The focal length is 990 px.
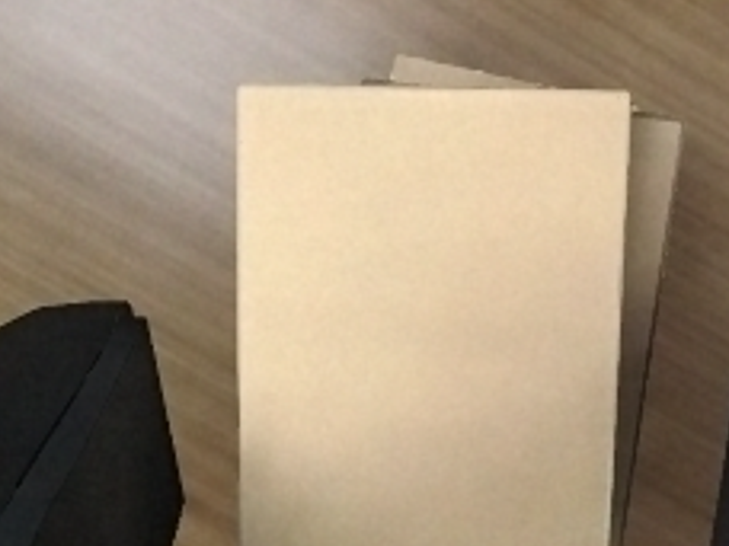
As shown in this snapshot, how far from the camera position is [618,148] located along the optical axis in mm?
73

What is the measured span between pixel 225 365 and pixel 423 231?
7.1 centimetres

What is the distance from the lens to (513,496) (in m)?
0.078

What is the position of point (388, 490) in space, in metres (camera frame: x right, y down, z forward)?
(0.002, 0.017, 0.079)

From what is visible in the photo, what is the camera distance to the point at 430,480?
0.078 meters

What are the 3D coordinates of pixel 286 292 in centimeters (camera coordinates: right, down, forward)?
(-0.6, 0.1, 7.7)

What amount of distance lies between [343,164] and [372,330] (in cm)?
1.3

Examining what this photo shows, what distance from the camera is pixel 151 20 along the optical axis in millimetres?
134

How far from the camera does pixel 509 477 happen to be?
0.078 meters

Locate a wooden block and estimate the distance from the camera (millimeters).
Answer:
(490, 483), 78 millimeters

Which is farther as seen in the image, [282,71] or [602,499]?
[282,71]

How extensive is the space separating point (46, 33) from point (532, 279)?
88mm

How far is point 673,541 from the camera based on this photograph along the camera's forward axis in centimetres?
13.8

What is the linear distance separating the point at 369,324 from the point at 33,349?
25mm

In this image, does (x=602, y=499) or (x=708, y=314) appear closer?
(x=602, y=499)

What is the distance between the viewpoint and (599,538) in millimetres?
78

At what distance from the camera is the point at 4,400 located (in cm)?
6.9

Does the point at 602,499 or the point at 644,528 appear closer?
the point at 602,499
